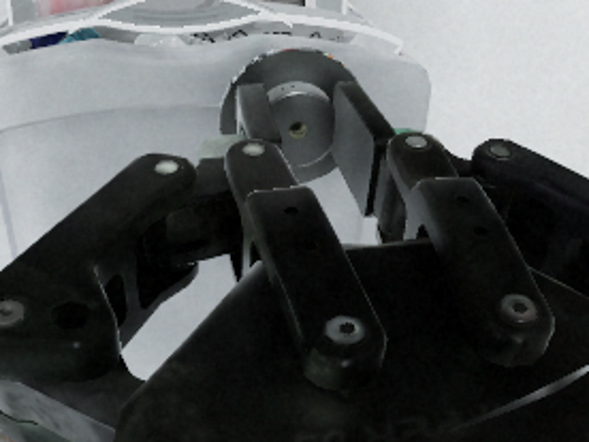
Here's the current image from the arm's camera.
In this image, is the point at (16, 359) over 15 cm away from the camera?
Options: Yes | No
No

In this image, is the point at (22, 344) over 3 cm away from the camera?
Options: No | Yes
Yes

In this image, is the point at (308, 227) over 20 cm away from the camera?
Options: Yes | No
No

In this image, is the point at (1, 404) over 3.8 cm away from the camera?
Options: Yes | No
Yes

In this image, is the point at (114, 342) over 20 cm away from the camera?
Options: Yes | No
No

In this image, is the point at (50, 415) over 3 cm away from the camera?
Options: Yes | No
Yes

